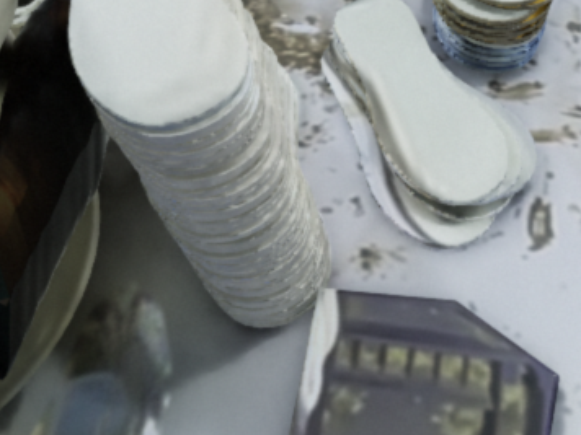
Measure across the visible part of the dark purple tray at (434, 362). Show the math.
Actual size ≈ 12.9 cm
Edges: (300, 380), (553, 418)
Size in pixels = sqrt((553 - 300)^2 + (418 - 380)^2) = 256 px
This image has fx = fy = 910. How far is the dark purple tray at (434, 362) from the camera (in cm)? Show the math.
Distance from the camera = focal length * actual size / size in pixels = 910 * 12.9 / 256 = 45.9 cm
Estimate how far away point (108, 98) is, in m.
0.360
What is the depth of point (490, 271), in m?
0.522
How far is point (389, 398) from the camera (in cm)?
45.9
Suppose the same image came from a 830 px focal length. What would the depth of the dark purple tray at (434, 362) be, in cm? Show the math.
Distance from the camera = focal length * actual size / size in pixels = 830 * 12.9 / 256 = 41.8 cm
